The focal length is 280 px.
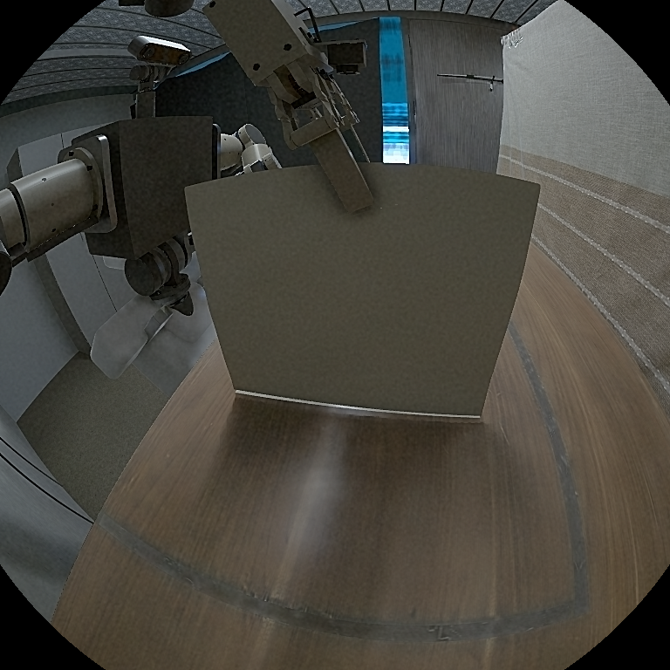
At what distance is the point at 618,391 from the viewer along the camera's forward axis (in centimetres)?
25.3

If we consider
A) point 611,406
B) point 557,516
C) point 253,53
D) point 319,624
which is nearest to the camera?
point 253,53

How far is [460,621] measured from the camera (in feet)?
0.379

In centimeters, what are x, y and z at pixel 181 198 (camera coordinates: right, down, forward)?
(-33.5, -29.9, 49.9)

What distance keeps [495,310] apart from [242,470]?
0.921 feet

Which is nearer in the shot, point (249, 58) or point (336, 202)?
point (249, 58)

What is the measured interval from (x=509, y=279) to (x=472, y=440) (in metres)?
0.164

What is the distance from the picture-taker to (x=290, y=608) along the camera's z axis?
0.140m

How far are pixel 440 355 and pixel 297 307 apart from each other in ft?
0.464

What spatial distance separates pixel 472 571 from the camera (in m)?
0.148

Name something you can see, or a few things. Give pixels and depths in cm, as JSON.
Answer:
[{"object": "thin rectangular slab", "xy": [313, 279], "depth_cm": 23.2}]

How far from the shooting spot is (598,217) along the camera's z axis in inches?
15.45

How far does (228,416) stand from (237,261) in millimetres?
179

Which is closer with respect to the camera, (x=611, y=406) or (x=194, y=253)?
(x=611, y=406)

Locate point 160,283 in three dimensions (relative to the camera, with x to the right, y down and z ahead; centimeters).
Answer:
(-40.9, -12.2, 56.3)

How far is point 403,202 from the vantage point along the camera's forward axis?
0.591 feet

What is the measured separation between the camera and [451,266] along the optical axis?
20.2 centimetres

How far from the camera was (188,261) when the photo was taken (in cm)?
64.6
